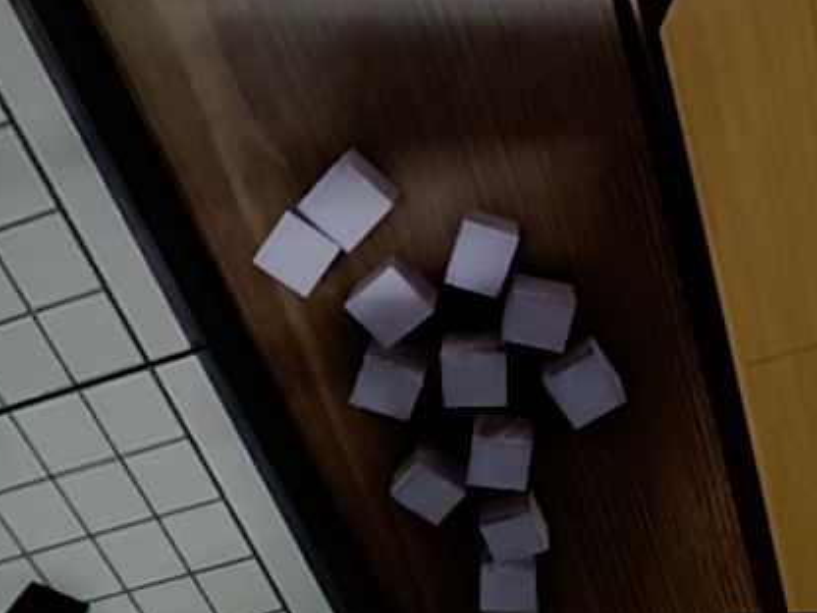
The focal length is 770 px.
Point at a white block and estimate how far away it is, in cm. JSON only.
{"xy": [389, 303], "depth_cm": 13.4}
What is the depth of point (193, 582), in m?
0.151
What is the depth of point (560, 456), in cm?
15.8
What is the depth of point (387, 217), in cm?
13.8
